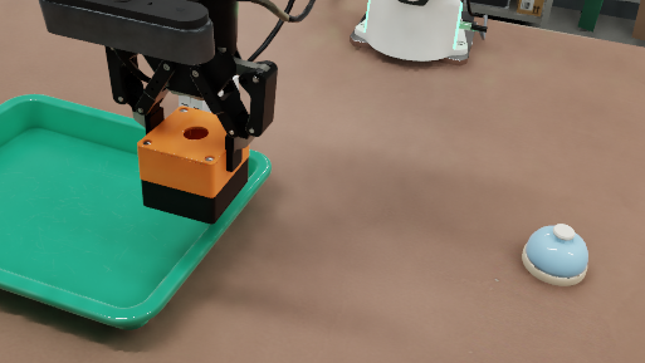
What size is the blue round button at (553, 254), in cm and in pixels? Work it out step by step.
Real span ~ 6.4 cm
Edges: (522, 254), (588, 254)
Apparent span = 588 - 522 = 66 px
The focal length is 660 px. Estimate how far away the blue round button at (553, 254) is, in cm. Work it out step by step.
Depth = focal length * real span / apparent span = 660 * 6.4 / 66 = 64.0 cm
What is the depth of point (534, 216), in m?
0.74
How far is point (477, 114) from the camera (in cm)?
92.1
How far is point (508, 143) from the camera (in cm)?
86.4
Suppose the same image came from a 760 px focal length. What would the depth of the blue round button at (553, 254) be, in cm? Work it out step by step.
Depth = focal length * real span / apparent span = 760 * 6.4 / 66 = 73.7 cm
